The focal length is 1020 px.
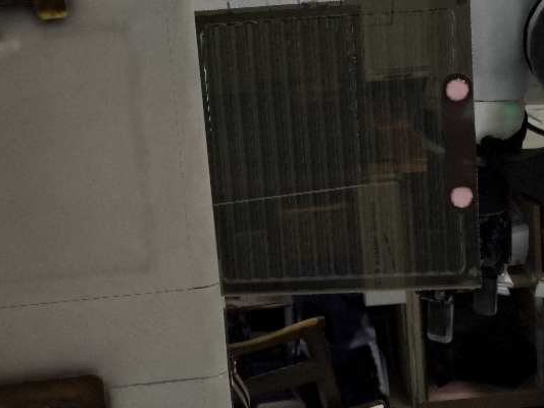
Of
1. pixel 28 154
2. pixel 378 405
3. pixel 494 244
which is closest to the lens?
pixel 28 154

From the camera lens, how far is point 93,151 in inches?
26.68

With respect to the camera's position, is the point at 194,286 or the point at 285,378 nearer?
the point at 194,286

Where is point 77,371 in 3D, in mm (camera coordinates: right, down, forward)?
(-133, 115, 700)

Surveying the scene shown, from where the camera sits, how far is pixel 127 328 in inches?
27.46

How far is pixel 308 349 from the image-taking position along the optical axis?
2110 mm

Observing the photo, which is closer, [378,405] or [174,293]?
[174,293]

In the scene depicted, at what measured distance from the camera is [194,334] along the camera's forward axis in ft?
2.302

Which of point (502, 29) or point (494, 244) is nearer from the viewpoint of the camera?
point (502, 29)

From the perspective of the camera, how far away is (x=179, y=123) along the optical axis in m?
0.676

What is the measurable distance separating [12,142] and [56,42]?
72mm

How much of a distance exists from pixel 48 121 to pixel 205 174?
0.109 metres

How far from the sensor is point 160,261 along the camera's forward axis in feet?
2.267

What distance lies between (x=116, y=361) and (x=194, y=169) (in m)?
0.143

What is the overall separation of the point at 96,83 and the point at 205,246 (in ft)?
0.428

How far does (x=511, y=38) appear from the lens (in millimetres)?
842

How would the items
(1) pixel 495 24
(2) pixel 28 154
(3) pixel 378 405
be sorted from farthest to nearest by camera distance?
(3) pixel 378 405 > (1) pixel 495 24 > (2) pixel 28 154

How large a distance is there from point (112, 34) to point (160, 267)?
0.519ft

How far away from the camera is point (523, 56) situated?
857mm

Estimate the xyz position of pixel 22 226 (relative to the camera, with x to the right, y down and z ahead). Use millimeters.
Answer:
(-166, 15, 683)

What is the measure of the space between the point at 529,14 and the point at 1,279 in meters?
0.469

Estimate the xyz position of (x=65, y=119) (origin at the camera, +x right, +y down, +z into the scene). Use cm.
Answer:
(-13.5, -5.5, 67.3)

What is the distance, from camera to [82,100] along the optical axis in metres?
0.671
